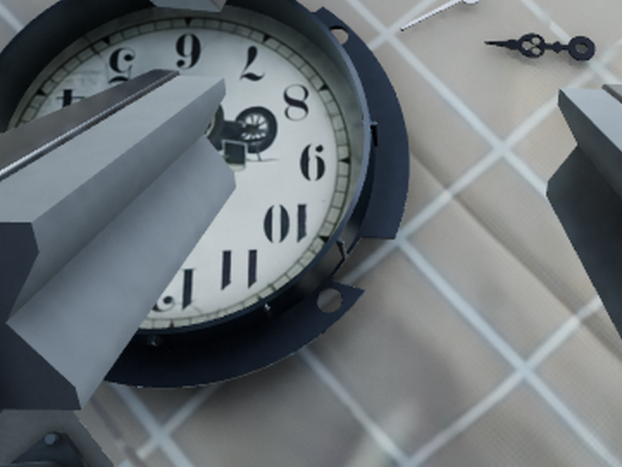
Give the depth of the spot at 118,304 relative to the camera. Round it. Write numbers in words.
Eight centimetres.

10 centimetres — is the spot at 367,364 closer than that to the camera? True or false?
False.

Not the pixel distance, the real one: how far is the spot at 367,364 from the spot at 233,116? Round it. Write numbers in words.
Eight centimetres.

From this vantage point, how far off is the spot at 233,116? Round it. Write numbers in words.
Nineteen centimetres.

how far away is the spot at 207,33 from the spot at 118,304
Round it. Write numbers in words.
Fourteen centimetres.

